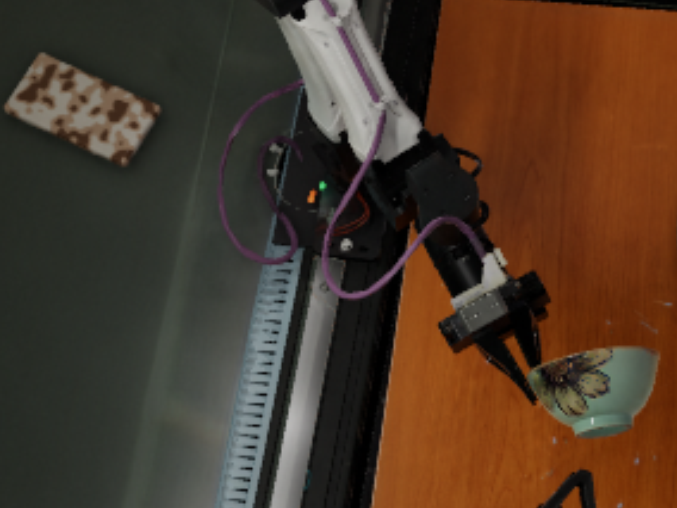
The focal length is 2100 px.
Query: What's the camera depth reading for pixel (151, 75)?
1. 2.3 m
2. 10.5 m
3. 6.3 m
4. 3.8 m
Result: 1.
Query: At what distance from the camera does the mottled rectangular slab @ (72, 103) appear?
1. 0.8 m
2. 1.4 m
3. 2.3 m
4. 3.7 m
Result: 3.
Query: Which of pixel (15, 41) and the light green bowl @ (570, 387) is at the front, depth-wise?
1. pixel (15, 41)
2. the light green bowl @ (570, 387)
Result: 2.
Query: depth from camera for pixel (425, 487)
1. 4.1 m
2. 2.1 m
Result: 2.
